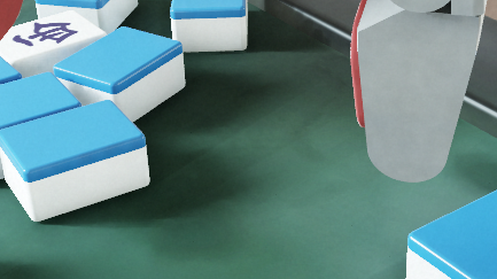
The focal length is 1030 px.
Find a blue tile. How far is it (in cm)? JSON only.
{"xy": [224, 25], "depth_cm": 46.9}
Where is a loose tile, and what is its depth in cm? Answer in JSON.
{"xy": [41, 99], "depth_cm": 39.4}
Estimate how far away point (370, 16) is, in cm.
22.7
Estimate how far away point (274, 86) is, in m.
0.45
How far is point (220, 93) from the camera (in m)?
0.44
